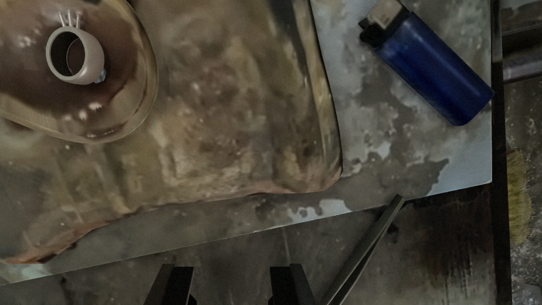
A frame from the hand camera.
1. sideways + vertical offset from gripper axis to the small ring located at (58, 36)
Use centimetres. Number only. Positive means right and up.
-7.3, 9.0
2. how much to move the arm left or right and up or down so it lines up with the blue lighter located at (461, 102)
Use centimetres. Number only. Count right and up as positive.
12.1, 6.0
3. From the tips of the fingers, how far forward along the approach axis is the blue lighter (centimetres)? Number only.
6.8
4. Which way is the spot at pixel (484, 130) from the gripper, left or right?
right
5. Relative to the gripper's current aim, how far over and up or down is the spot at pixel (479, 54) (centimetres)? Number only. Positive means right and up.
13.5, 8.3
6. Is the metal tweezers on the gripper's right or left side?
right
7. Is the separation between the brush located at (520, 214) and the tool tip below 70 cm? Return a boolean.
true
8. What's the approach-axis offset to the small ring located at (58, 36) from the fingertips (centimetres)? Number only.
4.7
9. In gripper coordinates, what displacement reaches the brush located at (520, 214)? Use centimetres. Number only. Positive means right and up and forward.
28.5, -6.6, 16.0
